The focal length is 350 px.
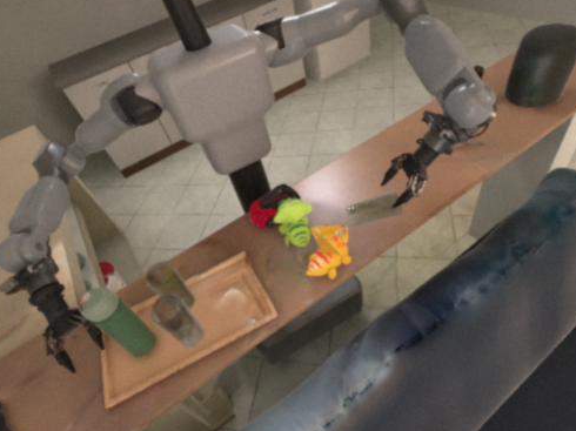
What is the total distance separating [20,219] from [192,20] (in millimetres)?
650

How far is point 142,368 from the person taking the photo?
804mm

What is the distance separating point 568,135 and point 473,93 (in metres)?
0.872

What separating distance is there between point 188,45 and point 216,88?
123 mm

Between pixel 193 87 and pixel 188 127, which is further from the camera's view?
pixel 188 127

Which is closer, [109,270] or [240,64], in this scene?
[240,64]

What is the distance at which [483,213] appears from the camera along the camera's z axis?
1.798 metres

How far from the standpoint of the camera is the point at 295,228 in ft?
3.060

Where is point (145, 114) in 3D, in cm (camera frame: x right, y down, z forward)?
(-37.2, -26.3, 90.6)

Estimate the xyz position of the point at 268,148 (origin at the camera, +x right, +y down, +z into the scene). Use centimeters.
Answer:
(-6.5, -22.2, 115.0)

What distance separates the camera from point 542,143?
1344 millimetres

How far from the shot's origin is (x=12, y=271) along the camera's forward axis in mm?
811

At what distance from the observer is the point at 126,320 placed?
29.27 inches

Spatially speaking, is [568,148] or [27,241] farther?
[568,148]

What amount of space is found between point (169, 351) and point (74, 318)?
0.226 meters

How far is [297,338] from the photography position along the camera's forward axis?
1.573m

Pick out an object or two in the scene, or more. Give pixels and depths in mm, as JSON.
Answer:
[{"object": "green bottle", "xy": [124, 335], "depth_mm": 753}, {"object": "green toy dinosaur", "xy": [297, 234], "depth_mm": 926}, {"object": "yellow toy dinosaur", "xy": [332, 241], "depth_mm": 798}, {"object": "large dark cylinder", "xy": [557, 61], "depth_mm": 1053}, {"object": "drinking glass", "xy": [354, 215], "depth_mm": 935}]

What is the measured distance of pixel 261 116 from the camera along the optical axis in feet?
3.471
